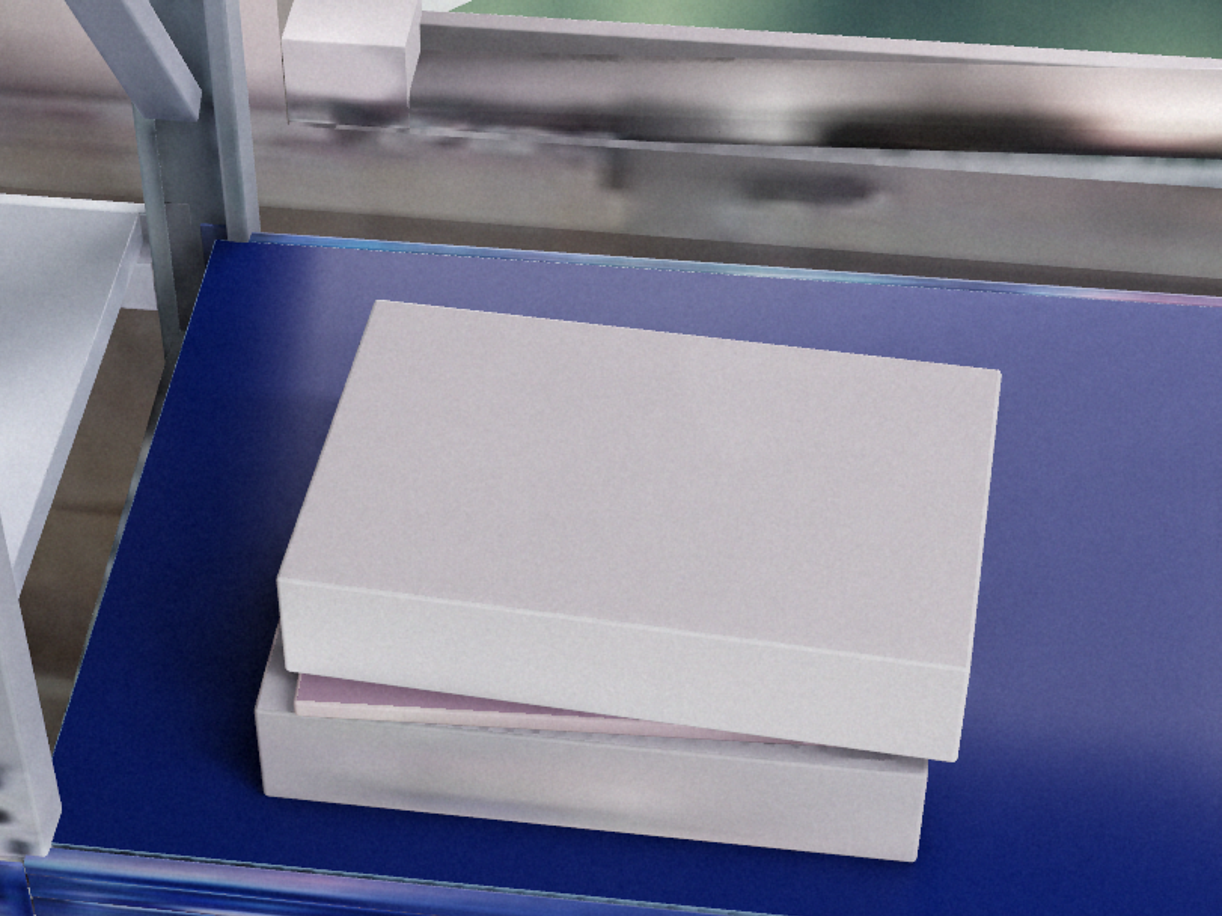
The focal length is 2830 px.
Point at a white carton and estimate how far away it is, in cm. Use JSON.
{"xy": [502, 514], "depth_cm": 104.9}
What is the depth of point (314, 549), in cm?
103.9
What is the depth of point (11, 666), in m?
1.011
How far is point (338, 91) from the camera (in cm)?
154.3
